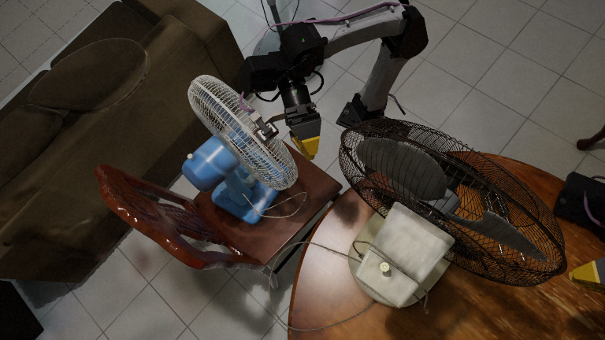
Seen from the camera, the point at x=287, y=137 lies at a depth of 2.1 metres.
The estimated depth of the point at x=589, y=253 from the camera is 1.0 metres.
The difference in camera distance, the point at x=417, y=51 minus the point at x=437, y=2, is -1.4 metres.
